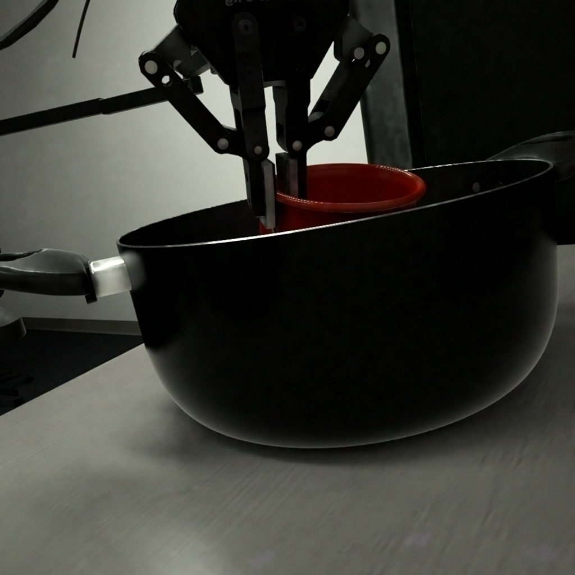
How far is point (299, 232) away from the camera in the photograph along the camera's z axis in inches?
7.88

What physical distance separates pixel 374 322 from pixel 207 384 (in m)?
0.08

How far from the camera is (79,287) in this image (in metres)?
0.24

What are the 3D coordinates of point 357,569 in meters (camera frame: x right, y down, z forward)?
(0.023, 0.093, 0.175)

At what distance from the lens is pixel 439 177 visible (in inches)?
15.42

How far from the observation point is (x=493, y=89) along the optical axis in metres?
0.58

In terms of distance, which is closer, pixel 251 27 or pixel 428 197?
pixel 251 27

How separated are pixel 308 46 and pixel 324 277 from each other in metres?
0.12

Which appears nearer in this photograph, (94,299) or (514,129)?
(94,299)

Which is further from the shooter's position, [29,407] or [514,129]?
[514,129]

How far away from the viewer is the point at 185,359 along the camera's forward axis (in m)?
0.24

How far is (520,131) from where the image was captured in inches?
22.86

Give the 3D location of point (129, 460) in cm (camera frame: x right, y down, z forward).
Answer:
(-8.1, 8.8, 27.1)

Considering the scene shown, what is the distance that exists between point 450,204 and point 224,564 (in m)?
0.15

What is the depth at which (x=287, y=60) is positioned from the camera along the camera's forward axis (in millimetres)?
257

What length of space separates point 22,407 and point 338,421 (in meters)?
0.25

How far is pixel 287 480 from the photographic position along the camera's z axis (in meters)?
0.23
